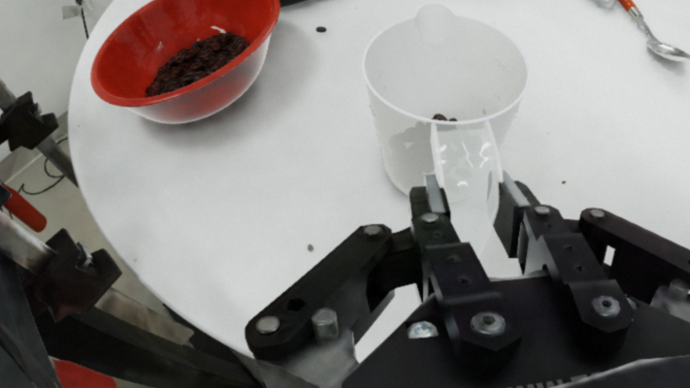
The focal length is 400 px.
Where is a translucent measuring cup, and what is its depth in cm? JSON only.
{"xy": [473, 80], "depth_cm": 23.9}
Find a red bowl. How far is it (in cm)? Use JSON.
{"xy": [200, 1], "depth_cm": 32.9}
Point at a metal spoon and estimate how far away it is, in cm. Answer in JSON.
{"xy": [652, 43], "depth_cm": 33.2}
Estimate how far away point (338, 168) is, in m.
0.258
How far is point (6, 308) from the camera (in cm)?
10.9
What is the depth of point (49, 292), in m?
0.153
